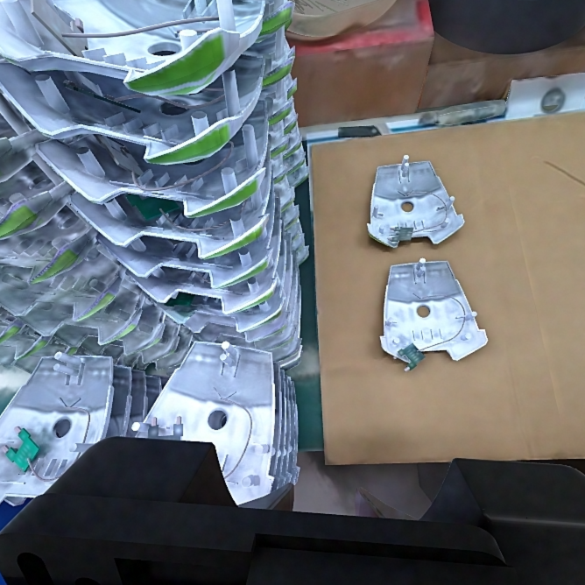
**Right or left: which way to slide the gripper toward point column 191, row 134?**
left

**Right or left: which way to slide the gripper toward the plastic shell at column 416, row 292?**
right

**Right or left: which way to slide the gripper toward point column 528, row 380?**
right

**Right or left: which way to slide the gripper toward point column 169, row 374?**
left

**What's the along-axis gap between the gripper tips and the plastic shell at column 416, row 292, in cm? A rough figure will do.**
23 centimeters

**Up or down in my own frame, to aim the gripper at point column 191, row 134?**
up

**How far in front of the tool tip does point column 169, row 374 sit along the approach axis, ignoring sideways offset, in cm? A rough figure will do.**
16 centimeters

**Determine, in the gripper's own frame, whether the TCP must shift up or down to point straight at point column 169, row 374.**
down

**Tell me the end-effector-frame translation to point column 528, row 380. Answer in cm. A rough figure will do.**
20 centimeters right / 4 centimeters down / 18 centimeters forward

